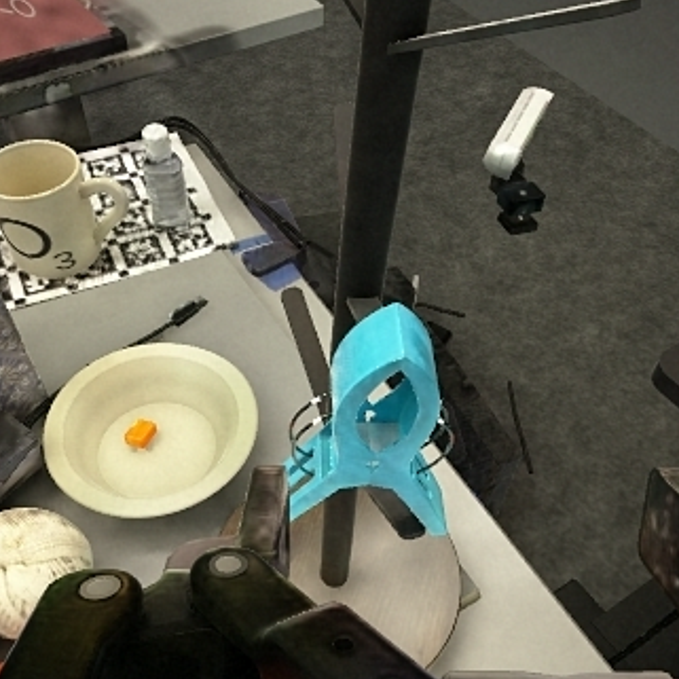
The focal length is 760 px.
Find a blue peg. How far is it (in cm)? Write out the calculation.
Position in the image: (396, 466)
Endpoints: (300, 408), (448, 421)
Size in the image = √((448 - 300)² + (421 - 408)²) = 149 px
Physical size ≈ 5.1 cm
Distance = focal length × physical size / size in the image = 760 × 5.1 / 149 = 26.0 cm
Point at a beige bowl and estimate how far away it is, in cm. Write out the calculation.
Position in the image: (159, 483)
Endpoints: (44, 430), (257, 430)
Size in the image = 257 - 44 = 213 px
Physical size ≈ 15.5 cm
Distance = focal length × physical size / size in the image = 760 × 15.5 / 213 = 55.3 cm
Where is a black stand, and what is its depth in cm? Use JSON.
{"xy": [379, 142], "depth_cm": 24.4}
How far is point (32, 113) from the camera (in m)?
1.060
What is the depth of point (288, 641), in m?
0.093
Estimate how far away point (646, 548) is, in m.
0.161
